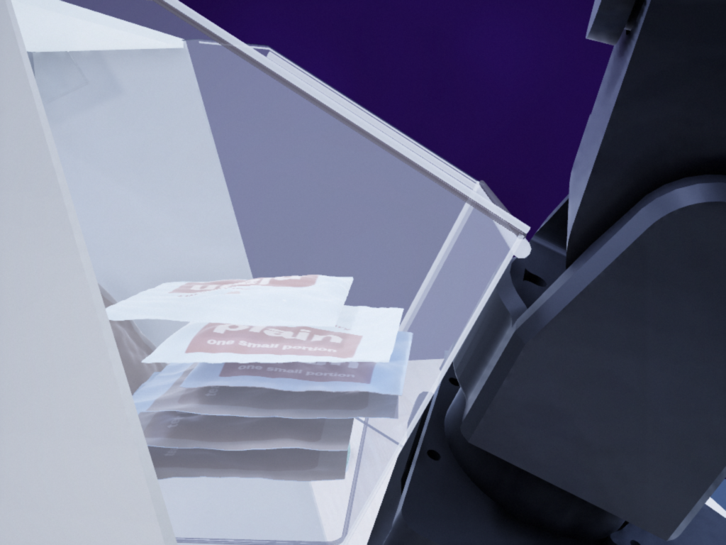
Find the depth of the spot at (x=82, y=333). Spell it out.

Seventeen centimetres.

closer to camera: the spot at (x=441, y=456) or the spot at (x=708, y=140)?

The spot at (x=708, y=140).

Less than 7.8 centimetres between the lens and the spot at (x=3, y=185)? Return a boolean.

False

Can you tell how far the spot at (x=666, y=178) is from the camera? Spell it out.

Seventeen centimetres.

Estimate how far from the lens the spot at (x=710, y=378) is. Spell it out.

Seventeen centimetres.

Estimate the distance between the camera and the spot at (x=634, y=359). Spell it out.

Seventeen centimetres.

